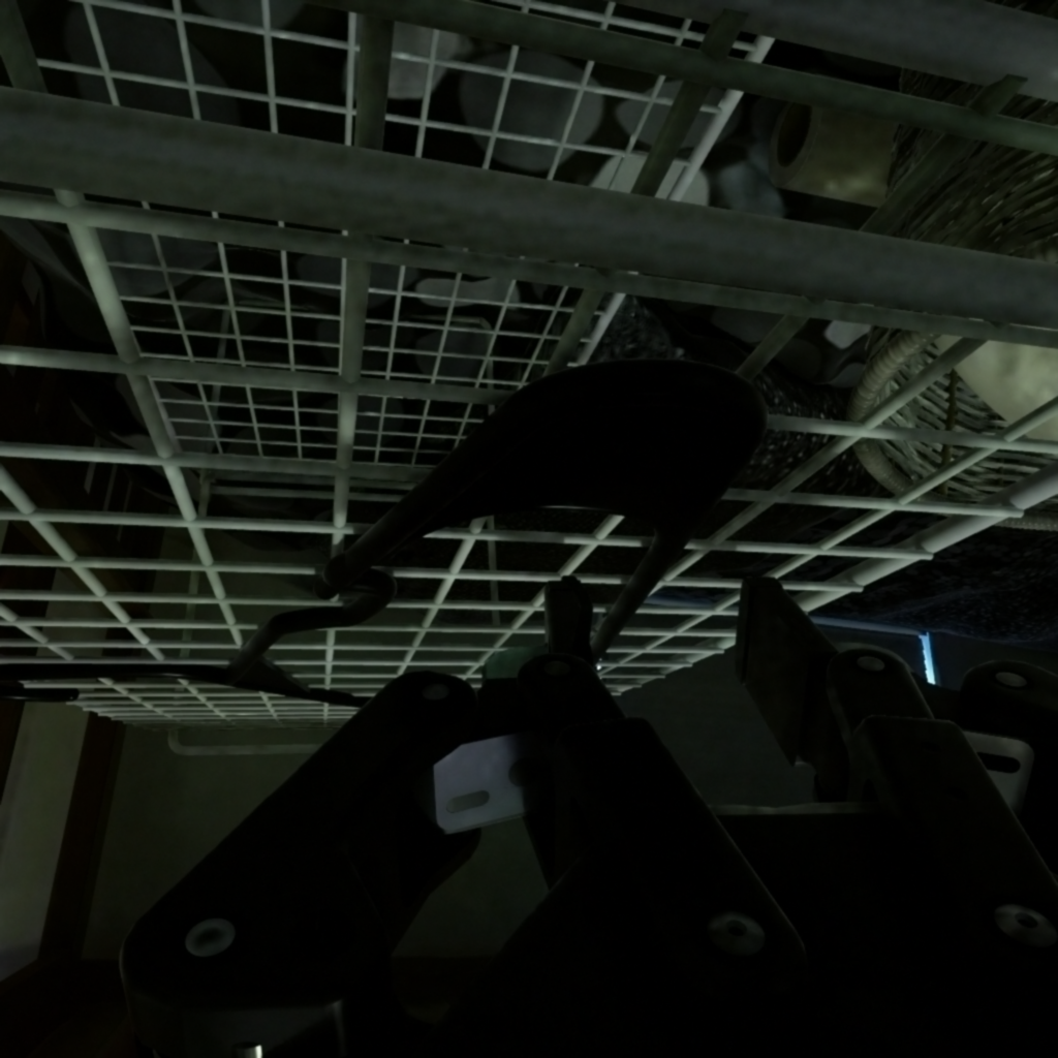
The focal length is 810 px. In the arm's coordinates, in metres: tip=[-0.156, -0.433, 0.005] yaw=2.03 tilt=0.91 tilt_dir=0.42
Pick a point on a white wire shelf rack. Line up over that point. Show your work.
White wire shelf rack: at (188, 71)
Spot straight below the gripper: (654, 576)
Gap right in the image ≈ -0.147 m
Gap up in the image ≈ -0.043 m, ignoring height (the point only appears above the landing spot because of the viewpoint)
Image right, in the arm's axes = (cos(yaw), sin(yaw)) = (cos(2.03), sin(2.03)) = (-0.443, 0.896)
Image up, in the arm's axes = (-sin(yaw), cos(yaw)) = (-0.896, -0.443)
Move = gap right * image right + gap up * image up = -0.147 * (-0.443, 0.896) + (-0.043) * (-0.896, -0.443) = (0.104, -0.113) m
Goal = tip + move = (-0.156, -0.433) + (0.104, -0.113) = (-0.052, -0.546) m
Length of the move = sqrt(0.104^2 + (-0.113)^2) = 0.154 m
Lined up to begin with (within 0.02 m)? 0.154 >= 0.02, so no
